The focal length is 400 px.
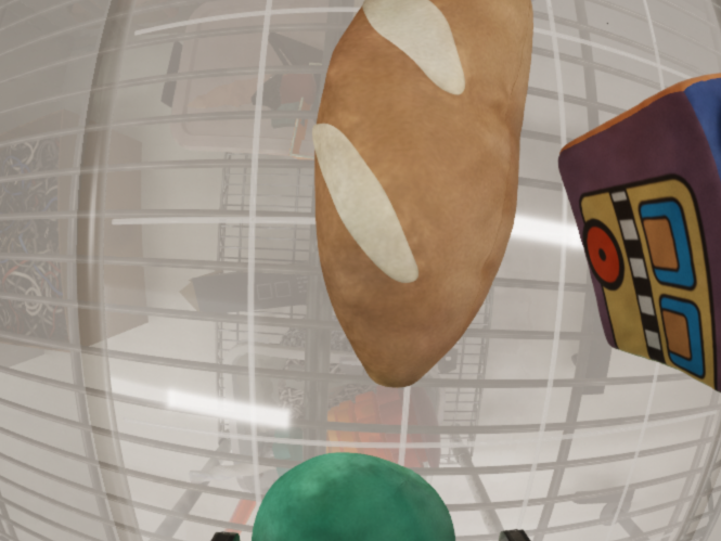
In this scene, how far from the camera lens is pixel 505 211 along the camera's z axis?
100 millimetres

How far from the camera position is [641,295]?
4.07 inches

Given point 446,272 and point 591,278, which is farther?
point 591,278

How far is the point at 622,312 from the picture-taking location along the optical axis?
0.117 meters

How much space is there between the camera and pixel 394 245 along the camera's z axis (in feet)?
0.286

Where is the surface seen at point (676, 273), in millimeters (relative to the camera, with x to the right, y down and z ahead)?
(84, 0, 83)

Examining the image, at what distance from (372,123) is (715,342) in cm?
10.1

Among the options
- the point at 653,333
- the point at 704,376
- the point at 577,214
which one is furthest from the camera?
the point at 577,214

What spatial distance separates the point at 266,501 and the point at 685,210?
0.143 m

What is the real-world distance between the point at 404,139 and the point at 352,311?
0.043 metres

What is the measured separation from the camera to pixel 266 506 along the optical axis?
0.106m

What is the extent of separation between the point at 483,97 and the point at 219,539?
0.144 meters

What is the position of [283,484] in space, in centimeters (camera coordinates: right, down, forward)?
(-2.4, 6.6, 11.0)

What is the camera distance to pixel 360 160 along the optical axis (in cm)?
8.9

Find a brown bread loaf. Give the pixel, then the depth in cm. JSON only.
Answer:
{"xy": [383, 179], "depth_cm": 8.7}

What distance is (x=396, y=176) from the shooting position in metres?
0.086

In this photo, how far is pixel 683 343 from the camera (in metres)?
0.086

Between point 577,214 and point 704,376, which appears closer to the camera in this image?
point 704,376
